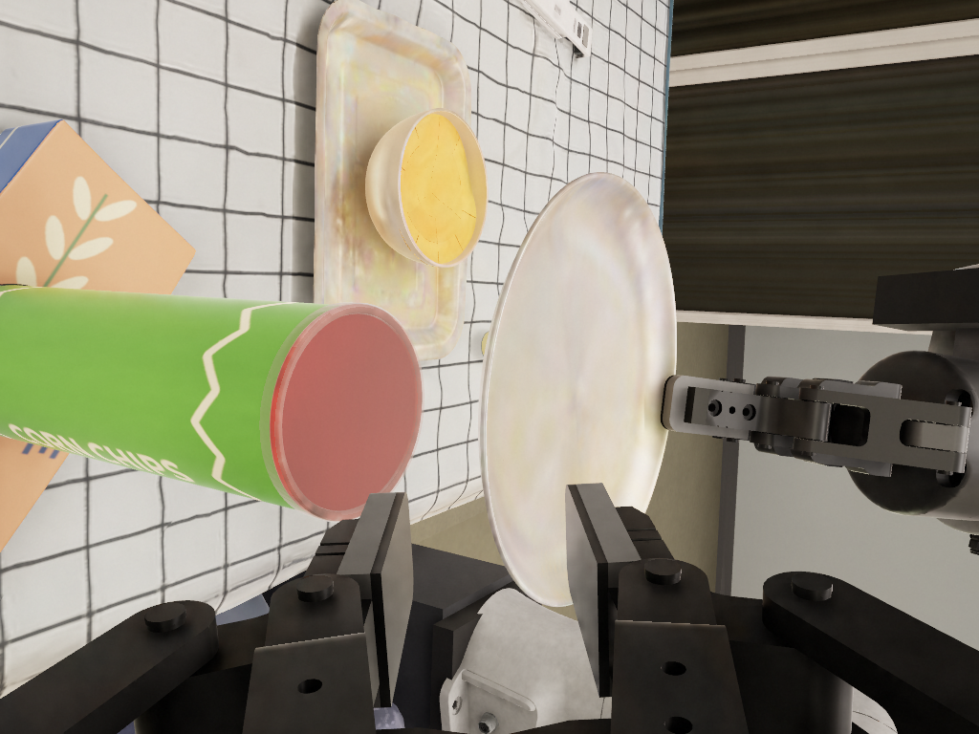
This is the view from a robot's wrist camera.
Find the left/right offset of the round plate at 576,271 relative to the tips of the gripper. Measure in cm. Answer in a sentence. Taken left-right from the claw, the round plate at 576,271 is located 3.0 centimetres right.
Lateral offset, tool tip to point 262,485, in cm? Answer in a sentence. The lateral offset of point 262,485 from the gripper fingertips is 6.6 centimetres left.
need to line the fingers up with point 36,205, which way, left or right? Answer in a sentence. Relative to the end effector, point 36,205 falls on the left.
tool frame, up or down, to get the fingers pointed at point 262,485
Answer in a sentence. For pointing at point 262,485, the required vertical shift in the end effector's frame is down.
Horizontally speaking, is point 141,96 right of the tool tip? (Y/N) N.
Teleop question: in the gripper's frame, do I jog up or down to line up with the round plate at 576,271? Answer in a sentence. To aim directly at the round plate at 576,271, the end effector must shift, in its own frame, up.
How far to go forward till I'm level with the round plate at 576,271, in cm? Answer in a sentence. The fingertips would draw level with the round plate at 576,271 after a forward move of 12.1 centimetres.
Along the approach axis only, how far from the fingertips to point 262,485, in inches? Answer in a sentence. To be level with point 262,485, the gripper must still advance 3.4 inches.
